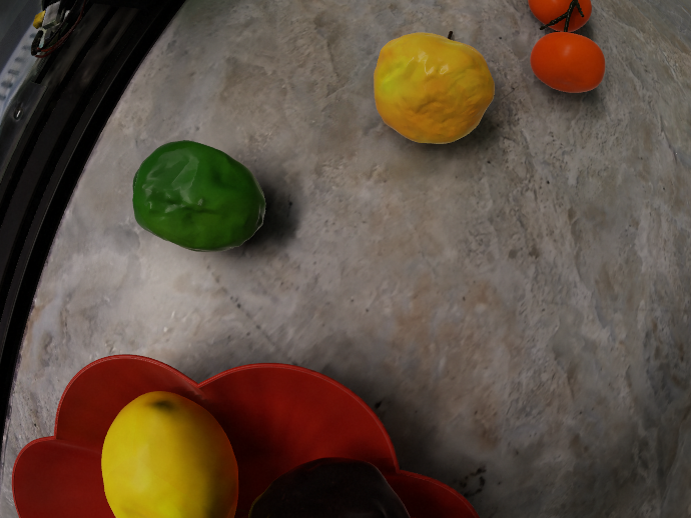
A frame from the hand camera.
The distance from the camera to the point at (412, 351) minus the distance to the small yellow fruit seen at (451, 98) comes out to 1.4 inches.
The actual distance between the large yellow lemon seen at (164, 493) and the small orange fruits seen at (569, 52) is close to 10.9 inches.
The point at (506, 512) lies at roughly 7.4 inches from the camera.
Of the large yellow lemon seen at (164, 493) and the green lime seen at (183, 193), the one sitting further away is the green lime.
From the lens, the point at (434, 122) is about 6.9 inches away.
